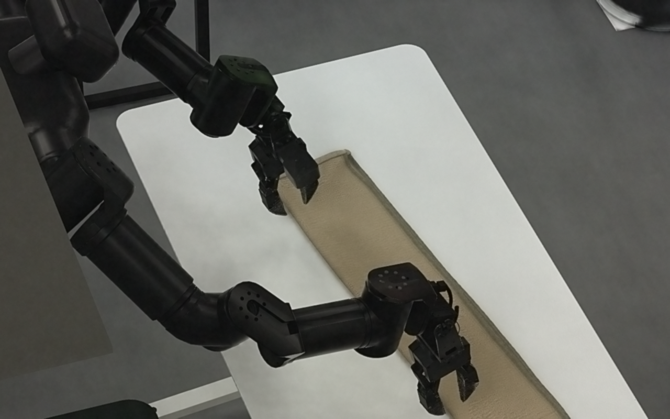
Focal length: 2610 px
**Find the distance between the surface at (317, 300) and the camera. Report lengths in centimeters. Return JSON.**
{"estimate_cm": 440}

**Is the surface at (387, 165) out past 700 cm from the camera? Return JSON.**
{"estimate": false}

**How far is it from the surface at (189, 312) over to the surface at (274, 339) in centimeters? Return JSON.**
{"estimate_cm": 13}

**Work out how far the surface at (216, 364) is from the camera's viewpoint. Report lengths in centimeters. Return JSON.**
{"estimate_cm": 538}

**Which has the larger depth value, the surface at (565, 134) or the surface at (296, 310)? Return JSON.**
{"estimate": "surface at (565, 134)"}

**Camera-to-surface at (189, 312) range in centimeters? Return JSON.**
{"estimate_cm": 373}

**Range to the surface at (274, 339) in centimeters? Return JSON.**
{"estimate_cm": 374}

